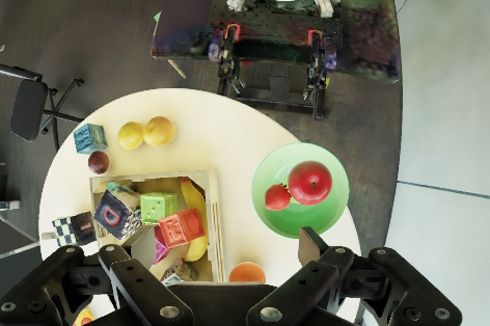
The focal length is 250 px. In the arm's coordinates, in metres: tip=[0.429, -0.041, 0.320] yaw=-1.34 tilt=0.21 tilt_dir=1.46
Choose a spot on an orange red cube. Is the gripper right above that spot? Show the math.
Orange red cube: pixel (186, 233)
Where the gripper would land: (264, 189)
Gap right in the picture ≈ -0.126 m
Gap up in the picture ≈ -0.071 m
Picture right, in the arm's axes = (cos(yaw), sin(yaw)) = (cos(-1.34), sin(-1.34)) = (0.229, -0.973)
Picture up, in the arm's axes = (-sin(yaw), cos(yaw)) = (0.973, 0.229)
Move = gap right · picture right + gap up · picture up = -0.126 · (0.229, -0.973) + (-0.071) · (0.973, 0.229) = (-0.098, 0.106) m
New position = tip + move = (0.429, -0.041) + (-0.098, 0.106) = (0.331, 0.065) m
Length of the move = √((-0.098)² + 0.106²) = 0.144 m
Lined up (within 0.02 m)? 0.144 ≥ 0.02, so no
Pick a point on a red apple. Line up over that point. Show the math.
Red apple: pixel (312, 190)
Where the gripper would land: (264, 189)
Gap right in the picture ≈ 0.080 m
Gap up in the picture ≈ 0.004 m
Picture right, in the arm's axes = (cos(yaw), sin(yaw)) = (cos(-1.34), sin(-1.34)) = (0.229, -0.973)
Picture up, in the arm's axes = (-sin(yaw), cos(yaw)) = (0.973, 0.229)
Move = gap right · picture right + gap up · picture up = 0.080 · (0.229, -0.973) + 0.004 · (0.973, 0.229) = (0.022, -0.077) m
New position = tip + move = (0.429, -0.041) + (0.022, -0.077) = (0.451, -0.118) m
Length of the move = √(0.022² + (-0.077)²) = 0.080 m
Lined up already (within 0.02 m)? 0.080 ≥ 0.02, so no
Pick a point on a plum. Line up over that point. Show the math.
Plum: pixel (103, 159)
Where the gripper would land: (264, 189)
Gap right in the picture ≈ -0.347 m
Gap up in the picture ≈ 0.056 m
Picture right, in the arm's axes = (cos(yaw), sin(yaw)) = (cos(-1.34), sin(-1.34)) = (0.229, -0.973)
Picture up, in the arm's axes = (-sin(yaw), cos(yaw)) = (0.973, 0.229)
Move = gap right · picture right + gap up · picture up = -0.347 · (0.229, -0.973) + 0.056 · (0.973, 0.229) = (-0.025, 0.350) m
New position = tip + move = (0.429, -0.041) + (-0.025, 0.350) = (0.404, 0.309) m
Length of the move = √((-0.025)² + 0.350²) = 0.351 m
Lined up already (within 0.02 m)? 0.351 ≥ 0.02, so no
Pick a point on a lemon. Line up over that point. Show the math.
Lemon: pixel (132, 139)
Where the gripper would land: (264, 189)
Gap right in the picture ≈ -0.261 m
Gap up in the picture ≈ 0.094 m
Picture right, in the arm's axes = (cos(yaw), sin(yaw)) = (cos(-1.34), sin(-1.34)) = (0.229, -0.973)
Picture up, in the arm's axes = (-sin(yaw), cos(yaw)) = (0.973, 0.229)
Move = gap right · picture right + gap up · picture up = -0.261 · (0.229, -0.973) + 0.094 · (0.973, 0.229) = (0.032, 0.275) m
New position = tip + move = (0.429, -0.041) + (0.032, 0.275) = (0.461, 0.234) m
Length of the move = √(0.032² + 0.275²) = 0.277 m
Lined up already (within 0.02 m)? 0.277 ≥ 0.02, so no
